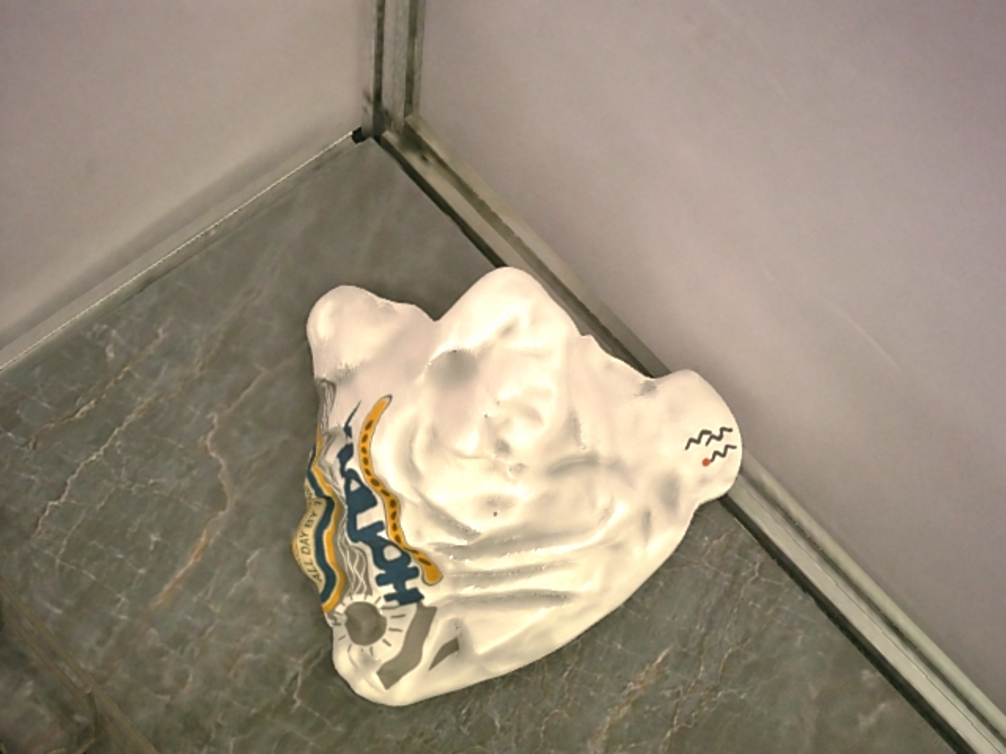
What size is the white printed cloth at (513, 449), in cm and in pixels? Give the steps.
Real size ≈ 25.7 cm
Endpoints: (302, 520), (708, 384)
Apparent size = sqrt((708 - 302)^2 + (520 - 384)^2) = 428 px
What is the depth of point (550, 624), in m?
1.266
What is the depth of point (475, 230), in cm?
145.5
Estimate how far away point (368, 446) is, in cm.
123.8
